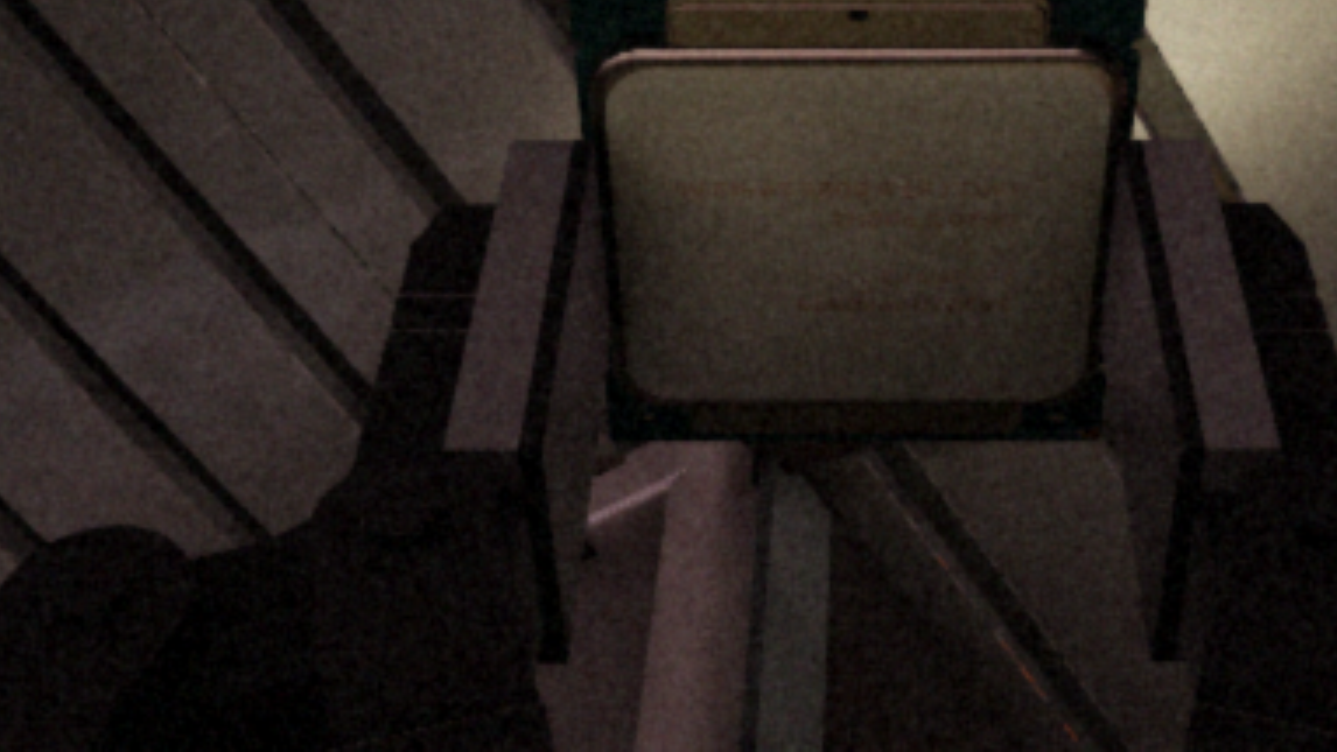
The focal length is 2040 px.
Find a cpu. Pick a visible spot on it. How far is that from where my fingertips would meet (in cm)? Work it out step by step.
Where the fingertips would meet: at (856, 264), depth ~ 16.7 cm
Cpu: at (771, 253), depth ~ 17.0 cm
Forward = object depth - fingertip depth = 17.0 - 16.7 = 0.3 cm
Right of the fingertips ~ -0.7 cm
Down from the fingertips ~ -0.1 cm
Straight-line distance = sqrt(forward**2 + right**2 + down**2) = sqrt(0.3**2 + (-0.7)**2 + (-0.1)**2) = 0.8 cm
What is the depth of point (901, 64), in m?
0.159
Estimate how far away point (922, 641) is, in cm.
40.4
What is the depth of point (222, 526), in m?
0.406
